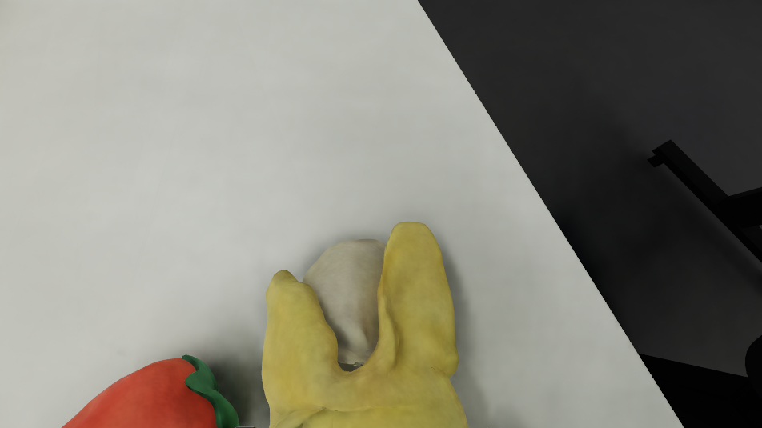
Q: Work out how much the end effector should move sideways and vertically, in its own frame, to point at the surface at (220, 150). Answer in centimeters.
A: It's 8.6cm left and 10.2cm up in the gripper's frame.
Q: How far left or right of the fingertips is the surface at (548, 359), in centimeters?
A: Estimate: 8.2cm right.
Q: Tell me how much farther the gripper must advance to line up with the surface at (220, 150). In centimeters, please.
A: I'd say 7.6cm.
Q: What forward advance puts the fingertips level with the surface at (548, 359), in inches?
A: That'd be 1.0in.
